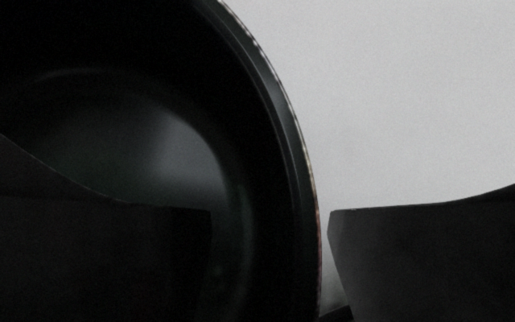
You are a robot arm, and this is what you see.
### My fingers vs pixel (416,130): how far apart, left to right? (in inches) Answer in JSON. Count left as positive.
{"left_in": -3.2}

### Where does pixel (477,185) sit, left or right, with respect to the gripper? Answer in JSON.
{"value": "right"}

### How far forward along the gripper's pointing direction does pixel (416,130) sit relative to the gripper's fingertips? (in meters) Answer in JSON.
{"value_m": 0.063}

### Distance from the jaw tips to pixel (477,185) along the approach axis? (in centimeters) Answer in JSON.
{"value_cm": 4.3}

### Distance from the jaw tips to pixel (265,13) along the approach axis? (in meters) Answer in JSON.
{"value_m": 0.108}

